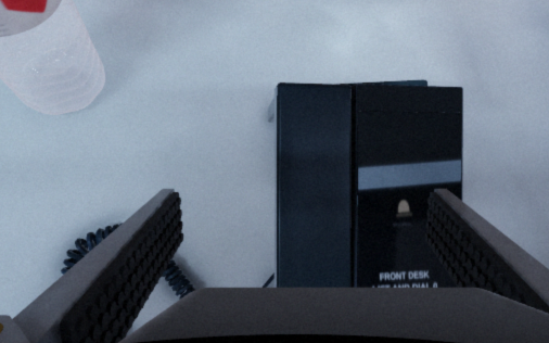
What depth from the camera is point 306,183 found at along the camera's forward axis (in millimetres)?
233

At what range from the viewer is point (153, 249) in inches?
4.80

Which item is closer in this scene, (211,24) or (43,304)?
(43,304)

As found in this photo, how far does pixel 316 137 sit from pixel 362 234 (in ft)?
0.216

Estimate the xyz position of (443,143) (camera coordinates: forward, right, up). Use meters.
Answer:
(0.240, 0.106, 0.017)

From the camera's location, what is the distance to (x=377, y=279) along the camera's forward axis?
24.2cm

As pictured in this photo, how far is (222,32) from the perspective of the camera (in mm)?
358

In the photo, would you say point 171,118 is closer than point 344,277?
No

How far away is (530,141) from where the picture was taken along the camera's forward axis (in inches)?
13.90

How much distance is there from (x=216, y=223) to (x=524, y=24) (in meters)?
0.390

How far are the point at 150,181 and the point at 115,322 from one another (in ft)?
0.705

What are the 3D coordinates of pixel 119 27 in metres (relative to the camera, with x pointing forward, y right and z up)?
(0.348, -0.137, 0.128)

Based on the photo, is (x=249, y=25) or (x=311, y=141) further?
(x=249, y=25)

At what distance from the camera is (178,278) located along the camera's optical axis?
27.2 centimetres

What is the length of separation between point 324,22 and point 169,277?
0.269 metres

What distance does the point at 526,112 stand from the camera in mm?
364

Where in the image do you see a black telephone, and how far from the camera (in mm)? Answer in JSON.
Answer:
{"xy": [319, 177], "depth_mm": 233}

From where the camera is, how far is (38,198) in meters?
0.292
